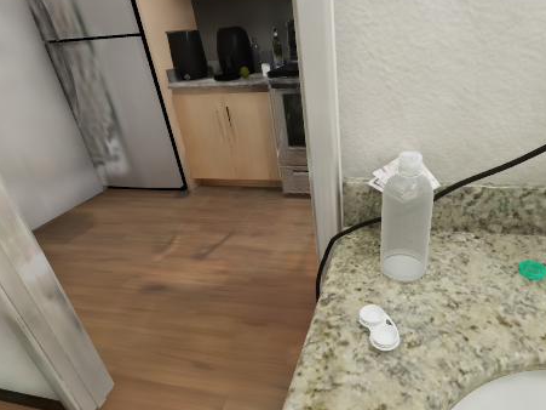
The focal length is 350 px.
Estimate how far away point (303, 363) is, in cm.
35.4
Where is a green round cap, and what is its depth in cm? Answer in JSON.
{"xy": [523, 268], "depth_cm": 45.9}
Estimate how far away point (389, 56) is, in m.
0.467
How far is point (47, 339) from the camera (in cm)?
105.6
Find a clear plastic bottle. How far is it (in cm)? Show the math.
Location: (406, 200)
Opposite edges: (381, 225), (430, 227)
Size in the image = sqrt((430 - 381)**2 + (227 - 225)**2) = 49 px
Physical size ~ 5.9 cm
Depth = focal length * physical size / size in the image = 350 * 5.9 / 49 = 42.1 cm
